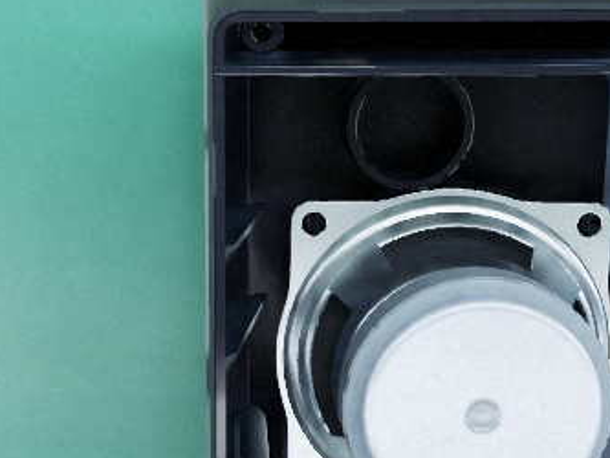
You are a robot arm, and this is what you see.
<question>Depth reading at the silver speaker driver at (484, 389) (inches)? Digits only.</question>
<answer>7.2</answer>
<question>Is it the spot at pixel (546, 359) or the spot at pixel (143, 74) that's closer to the camera?</question>
<answer>spot at pixel (546, 359)</answer>
<question>how far between the silver speaker driver at (484, 389) and the spot at pixel (39, 339)
I need it in inches. Digits only.</question>
<answer>4.0</answer>
<question>How much distance lies between the spot at pixel (96, 323) and the spot at pixel (130, 277), point to point (inches)? Digits only.</question>
<answer>0.5</answer>
